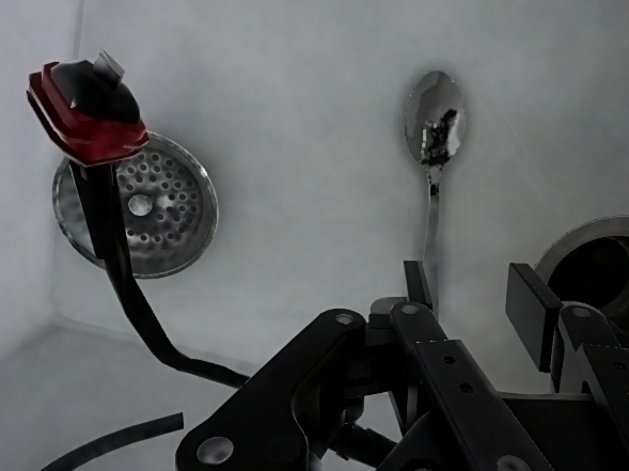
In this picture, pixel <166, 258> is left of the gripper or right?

left

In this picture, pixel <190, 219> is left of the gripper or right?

left

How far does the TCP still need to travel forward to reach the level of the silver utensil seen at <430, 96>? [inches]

3.6

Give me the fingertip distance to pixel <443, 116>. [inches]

4.4

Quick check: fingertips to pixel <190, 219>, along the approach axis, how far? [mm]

68

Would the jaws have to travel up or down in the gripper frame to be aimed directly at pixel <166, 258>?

down

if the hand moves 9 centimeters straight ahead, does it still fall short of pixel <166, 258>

no

